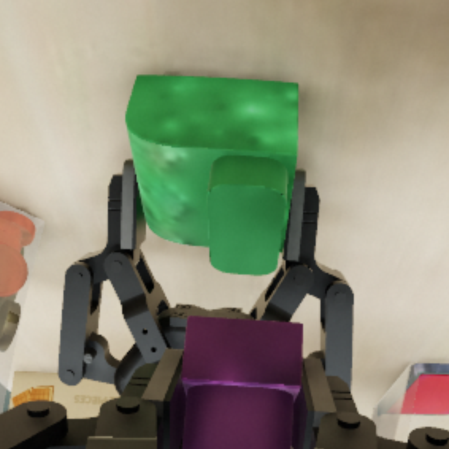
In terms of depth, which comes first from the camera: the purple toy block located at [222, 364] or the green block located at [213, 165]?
The nearer one is the purple toy block.
